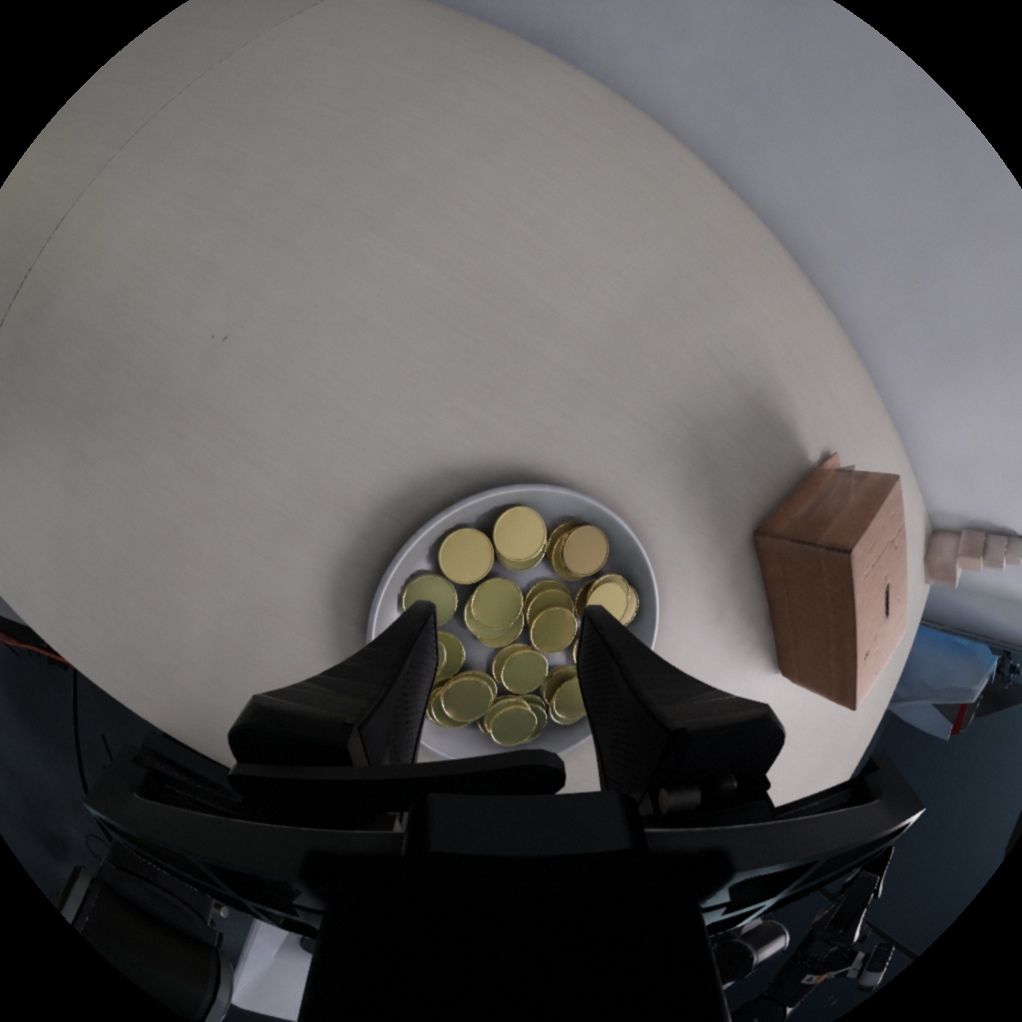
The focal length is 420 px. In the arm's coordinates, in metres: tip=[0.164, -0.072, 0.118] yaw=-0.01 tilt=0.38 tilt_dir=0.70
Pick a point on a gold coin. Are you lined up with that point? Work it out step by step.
Gold coin: at (523, 542)
Going straight down, the gripper lands at: (445, 553)
Gap right in the image ~ 0.047 m
Gap up in the image ~ 0.005 m
Image right, in the arm's axes = (cos(yaw), sin(yaw)) = (cos(-0.01), sin(-0.01)) = (1.000, -0.010)
Image up, in the arm's axes = (-sin(yaw), cos(yaw)) = (0.010, 1.000)
Move = gap right * image right + gap up * image up = 0.047 * (1.000, -0.010) + 0.005 * (0.010, 1.000) = (0.047, 0.005) m
Target = tip + move = (0.164, -0.072) + (0.047, 0.005) = (0.211, -0.067) m
Length of the move = sqrt(0.047**2 + 0.005**2) = 0.047 m
Lined up (within 0.02 m)? 0.047 >= 0.02, so no
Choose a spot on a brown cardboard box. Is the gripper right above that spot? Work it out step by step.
Brown cardboard box: at (834, 622)
Going straight down, the gripper lands at: (445, 553)
Gap right in the image ~ 0.307 m
Gap up in the image ~ -0.062 m
Image right, in the arm's axes = (cos(yaw), sin(yaw)) = (cos(-0.01), sin(-0.01)) = (1.000, -0.010)
Image up, in the arm's axes = (-sin(yaw), cos(yaw)) = (0.010, 1.000)
Move = gap right * image right + gap up * image up = 0.307 * (1.000, -0.010) + (-0.062) * (0.010, 1.000) = (0.306, -0.065) m
Target = tip + move = (0.164, -0.072) + (0.306, -0.065) = (0.470, -0.137) m
Length of the move = sqrt(0.306**2 + (-0.065)**2) = 0.313 m
Lined up (within 0.02 m)? 0.313 >= 0.02, so no
